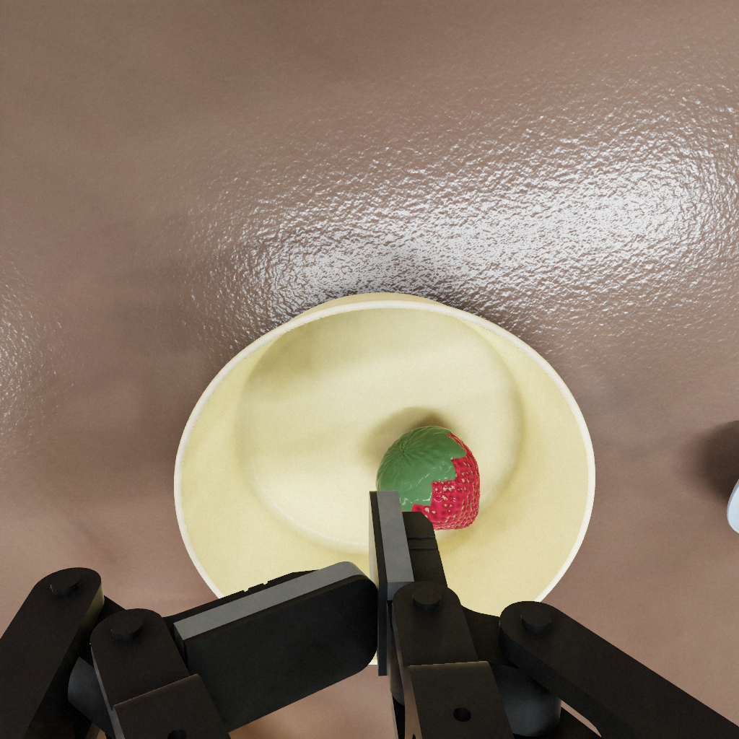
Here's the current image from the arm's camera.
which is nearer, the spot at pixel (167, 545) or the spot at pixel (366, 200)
Comparing the spot at pixel (167, 545) with the spot at pixel (366, 200), the nearer to the camera is the spot at pixel (366, 200).
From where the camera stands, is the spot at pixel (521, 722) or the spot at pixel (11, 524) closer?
Of the two, the spot at pixel (521, 722) and the spot at pixel (11, 524), the one nearest the camera is the spot at pixel (521, 722).
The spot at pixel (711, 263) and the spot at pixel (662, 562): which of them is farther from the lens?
Comparing the spot at pixel (662, 562) and the spot at pixel (711, 263), the more distant object is the spot at pixel (662, 562).
